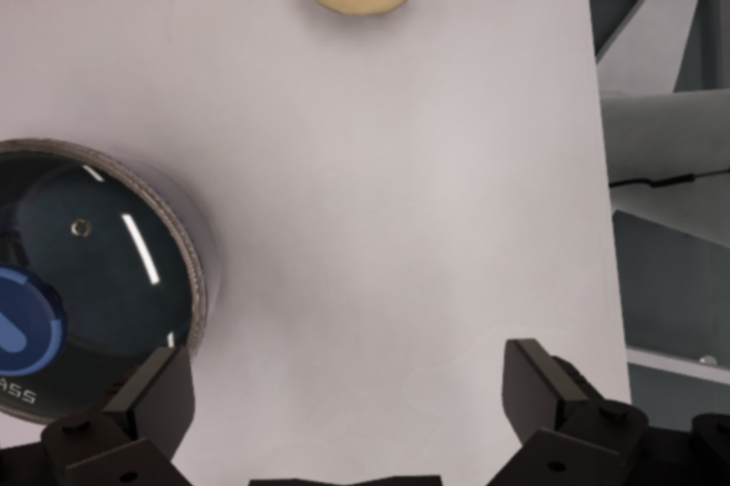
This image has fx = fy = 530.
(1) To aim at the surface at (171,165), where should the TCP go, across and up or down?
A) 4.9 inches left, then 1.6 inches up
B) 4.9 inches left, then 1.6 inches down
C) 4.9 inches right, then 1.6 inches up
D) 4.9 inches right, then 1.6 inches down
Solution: A)
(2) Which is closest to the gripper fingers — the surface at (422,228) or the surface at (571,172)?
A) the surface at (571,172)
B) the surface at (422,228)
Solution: B)
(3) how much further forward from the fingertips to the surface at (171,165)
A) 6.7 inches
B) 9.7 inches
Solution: B)
